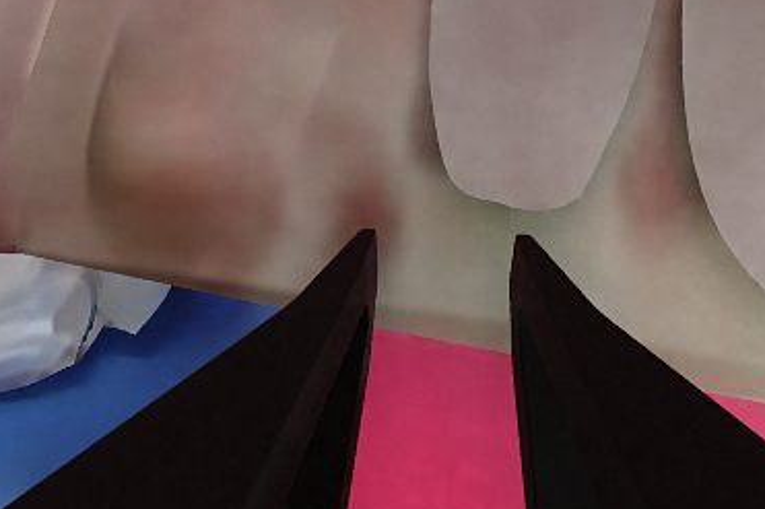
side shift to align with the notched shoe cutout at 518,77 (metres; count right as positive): +0.018
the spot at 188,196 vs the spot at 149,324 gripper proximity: spot at 188,196
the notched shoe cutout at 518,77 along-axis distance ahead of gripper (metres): 0.046
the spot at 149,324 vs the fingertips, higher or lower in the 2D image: lower
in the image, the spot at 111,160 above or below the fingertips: above
